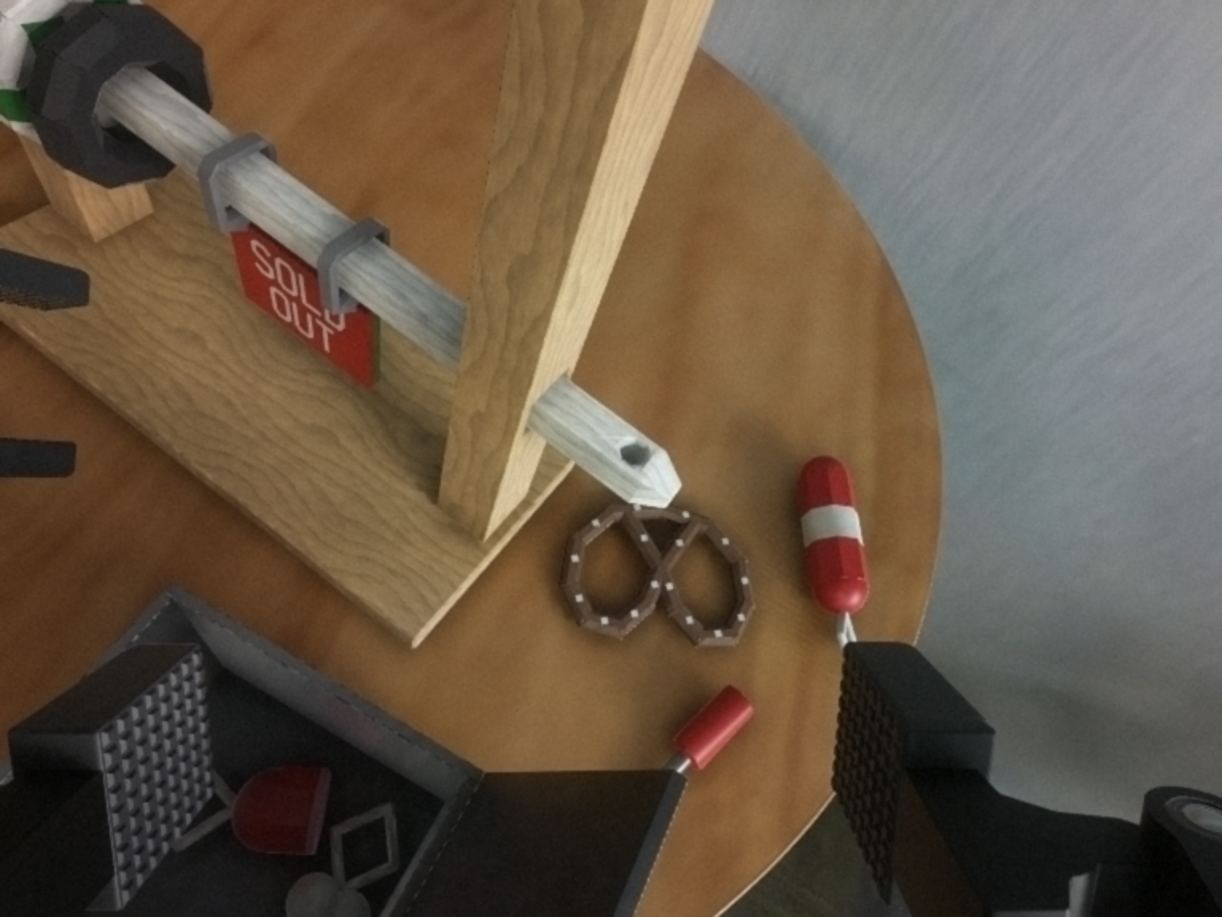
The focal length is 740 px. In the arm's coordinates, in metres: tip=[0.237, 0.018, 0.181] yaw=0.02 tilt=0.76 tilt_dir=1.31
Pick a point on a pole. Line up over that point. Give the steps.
Pole: at (648, 479)
Going straight down, the gripper lands at: (430, 824)
Error right in the picture: about 0.043 m
Error up in the picture: about 0.079 m
Picture right, in the arm's axes = (cos(yaw), sin(yaw)) = (cos(0.02), sin(0.02)) = (1.000, 0.020)
Picture up, in the arm's axes = (-sin(yaw), cos(yaw)) = (-0.020, 1.000)
Move = error right * picture right + error up * picture up = 0.043 * (1.000, 0.020) + 0.079 * (-0.020, 1.000) = (0.041, 0.080) m
New position = tip + move = (0.237, 0.018) + (0.041, 0.080) = (0.278, 0.098) m
Length of the move = sqrt(0.041^2 + 0.080^2) = 0.090 m
Already lined up (within 0.02 m)? 0.090 >= 0.02, so no
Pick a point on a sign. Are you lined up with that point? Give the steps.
Sign: at (309, 319)
Going straight down, the gripper lands at: (430, 824)
Error right in the picture: about -0.061 m
Error up in the picture: about 0.150 m
Picture right, in the arm's axes = (cos(yaw), sin(yaw)) = (cos(0.02), sin(0.02)) = (1.000, 0.020)
Picture up, in the arm's axes = (-sin(yaw), cos(yaw)) = (-0.020, 1.000)
Move = error right * picture right + error up * picture up = -0.061 * (1.000, 0.020) + 0.150 * (-0.020, 1.000) = (-0.064, 0.149) m
New position = tip + move = (0.237, 0.018) + (-0.064, 0.149) = (0.173, 0.167) m
Length of the move = sqrt((-0.064)^2 + 0.149^2) = 0.162 m
Lined up (within 0.02 m)? 0.162 >= 0.02, so no
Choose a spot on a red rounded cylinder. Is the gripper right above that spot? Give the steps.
Red rounded cylinder: at (817, 499)
Going straight down, the gripper lands at: (430, 824)
Error right in the picture: about 0.145 m
Error up in the picture: about 0.125 m
Picture right, in the arm's axes = (cos(yaw), sin(yaw)) = (cos(0.02), sin(0.02)) = (1.000, 0.020)
Picture up, in the arm's axes = (-sin(yaw), cos(yaw)) = (-0.020, 1.000)
Move = error right * picture right + error up * picture up = 0.145 * (1.000, 0.020) + 0.125 * (-0.020, 1.000) = (0.142, 0.128) m
New position = tip + move = (0.237, 0.018) + (0.142, 0.128) = (0.379, 0.146) m
Length of the move = sqrt(0.142^2 + 0.128^2) = 0.191 m
Lined up (within 0.02 m)? 0.191 >= 0.02, so no
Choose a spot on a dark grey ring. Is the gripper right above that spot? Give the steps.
Dark grey ring: at (97, 27)
Going straight down, the gripper lands at: (430, 824)
Error right in the picture: about -0.118 m
Error up in the picture: about 0.188 m
Picture right, in the arm's axes = (cos(yaw), sin(yaw)) = (cos(0.02), sin(0.02)) = (1.000, 0.020)
Picture up, in the arm's axes = (-sin(yaw), cos(yaw)) = (-0.020, 1.000)
Move = error right * picture right + error up * picture up = -0.118 * (1.000, 0.020) + 0.188 * (-0.020, 1.000) = (-0.122, 0.186) m
New position = tip + move = (0.237, 0.018) + (-0.122, 0.186) = (0.115, 0.204) m
Length of the move = sqrt((-0.122)^2 + 0.186^2) = 0.222 m
Lined up (within 0.02 m)? 0.222 >= 0.02, so no
